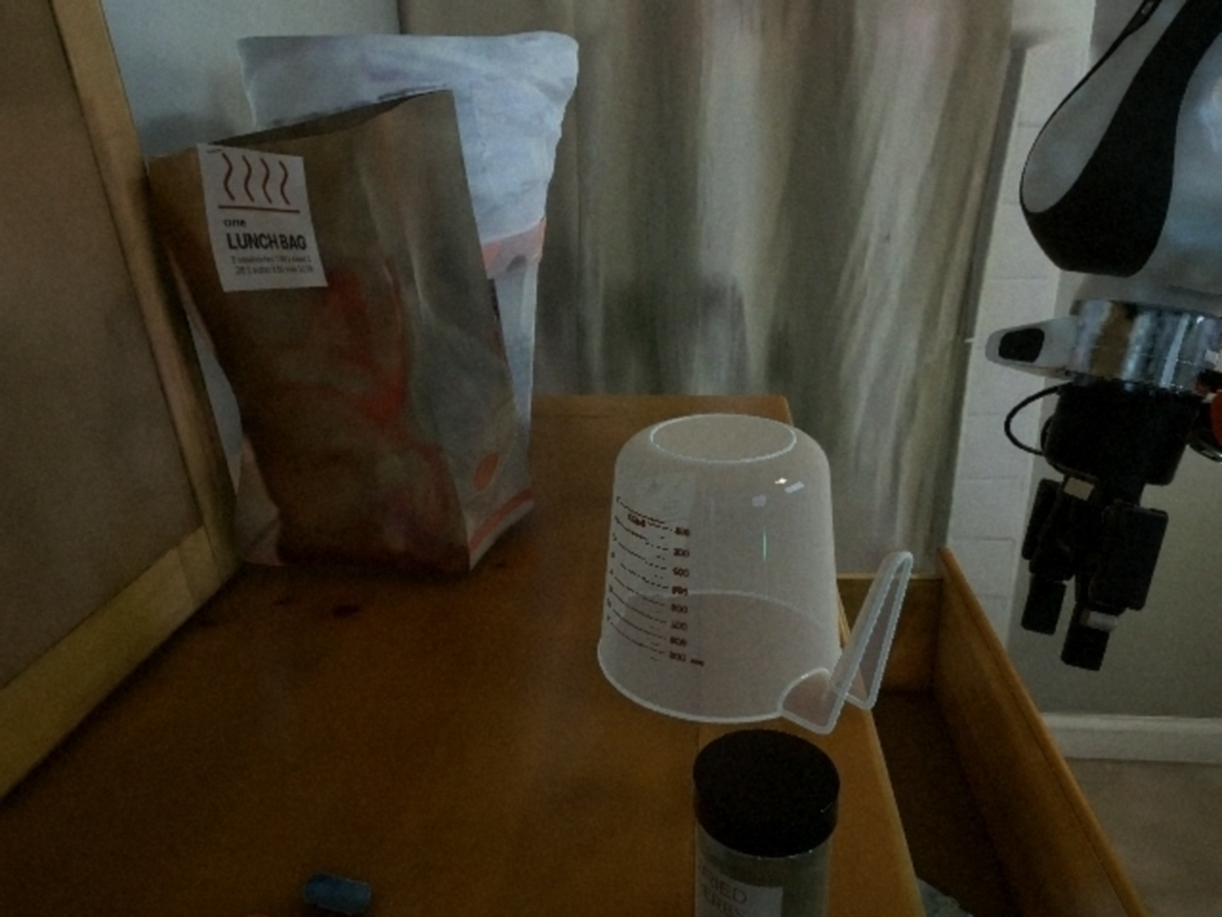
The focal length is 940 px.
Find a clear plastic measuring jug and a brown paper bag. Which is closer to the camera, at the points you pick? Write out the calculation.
Clear plastic measuring jug: at (753, 535), depth: about 42.6 cm
Brown paper bag: at (342, 381), depth: about 55.4 cm
Depths: 42.6 < 55.4
Answer: clear plastic measuring jug
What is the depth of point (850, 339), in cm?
140.5
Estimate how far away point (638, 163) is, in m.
1.303
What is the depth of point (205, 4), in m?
0.802
